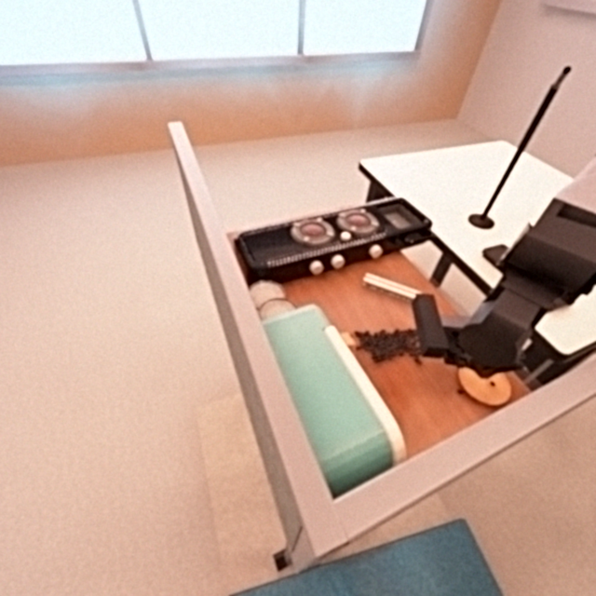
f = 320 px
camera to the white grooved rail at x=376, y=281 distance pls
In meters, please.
0.67
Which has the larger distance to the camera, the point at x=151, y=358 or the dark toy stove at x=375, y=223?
point at x=151, y=358
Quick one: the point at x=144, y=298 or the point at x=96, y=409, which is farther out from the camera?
point at x=144, y=298
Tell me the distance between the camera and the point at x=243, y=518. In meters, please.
1.00
